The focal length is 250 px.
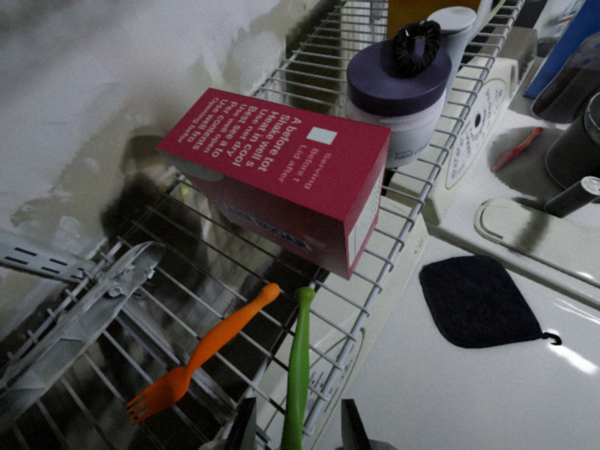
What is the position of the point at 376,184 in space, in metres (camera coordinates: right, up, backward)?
(0.050, 0.026, -0.161)

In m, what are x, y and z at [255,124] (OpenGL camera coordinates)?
(-0.030, 0.067, -0.165)

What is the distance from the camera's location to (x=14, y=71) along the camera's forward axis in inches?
8.06

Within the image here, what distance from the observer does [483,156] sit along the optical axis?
24.28 inches

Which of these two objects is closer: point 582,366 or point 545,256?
point 582,366

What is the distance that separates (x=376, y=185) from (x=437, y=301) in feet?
1.377

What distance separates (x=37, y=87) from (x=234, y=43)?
0.810ft

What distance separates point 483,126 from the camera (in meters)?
0.581

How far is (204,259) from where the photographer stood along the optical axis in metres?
0.504

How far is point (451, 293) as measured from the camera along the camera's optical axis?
0.471m

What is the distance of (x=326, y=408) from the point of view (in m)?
0.398

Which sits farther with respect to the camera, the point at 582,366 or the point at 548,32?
the point at 548,32

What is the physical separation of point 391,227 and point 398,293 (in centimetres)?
13.1

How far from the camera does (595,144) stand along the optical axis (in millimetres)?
454

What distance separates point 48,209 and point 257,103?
261 millimetres

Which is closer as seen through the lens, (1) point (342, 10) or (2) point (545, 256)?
(2) point (545, 256)

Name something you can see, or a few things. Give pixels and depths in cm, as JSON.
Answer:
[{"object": "long off-white lid", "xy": [526, 223], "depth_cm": 51.2}, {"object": "black pot holder", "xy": [467, 311], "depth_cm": 45.3}, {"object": "dark shaker", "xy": [587, 187], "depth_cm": 44.5}, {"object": "pink sugar box", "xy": [298, 199], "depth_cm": 13.2}]

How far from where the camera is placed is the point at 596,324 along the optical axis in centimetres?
42.7
